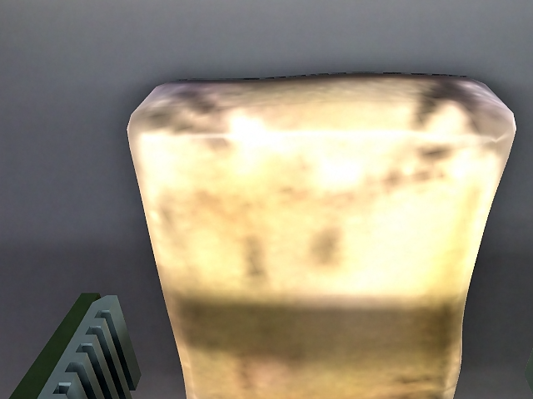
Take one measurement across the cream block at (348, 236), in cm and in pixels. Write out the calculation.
True span ≈ 7.0 cm
Opposite edges: (149, 236), (482, 236)
Apparent span = 482 - 149 = 333 px
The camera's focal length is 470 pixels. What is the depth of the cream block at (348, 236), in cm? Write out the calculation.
Depth = focal length · true span / apparent span = 470 · 7.0 / 333 = 9.9 cm
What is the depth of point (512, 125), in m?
0.089
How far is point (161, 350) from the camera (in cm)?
15.4
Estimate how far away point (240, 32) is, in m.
0.101
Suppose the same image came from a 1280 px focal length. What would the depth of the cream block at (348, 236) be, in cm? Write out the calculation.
Depth = focal length · true span / apparent span = 1280 · 7.0 / 333 = 26.9 cm
